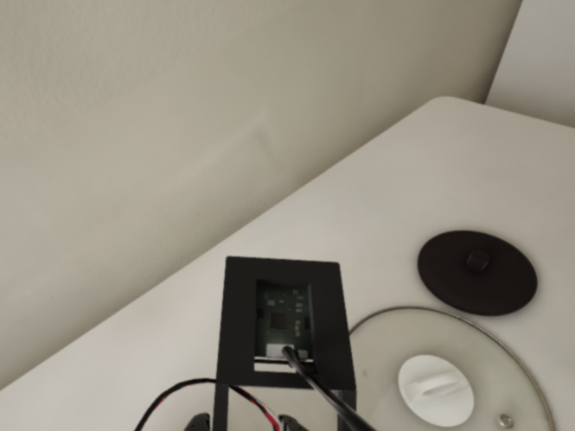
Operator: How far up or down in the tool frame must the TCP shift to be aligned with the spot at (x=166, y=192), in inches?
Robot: Up: 8.3 inches.
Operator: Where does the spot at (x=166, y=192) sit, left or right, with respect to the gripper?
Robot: Left.
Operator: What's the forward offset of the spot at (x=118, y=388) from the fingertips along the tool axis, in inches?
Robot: 9.0 inches.
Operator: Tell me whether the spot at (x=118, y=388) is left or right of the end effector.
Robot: Left.
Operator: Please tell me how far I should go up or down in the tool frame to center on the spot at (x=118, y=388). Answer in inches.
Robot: Down: 2.6 inches.
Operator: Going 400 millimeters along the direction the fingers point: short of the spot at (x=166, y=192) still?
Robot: No.
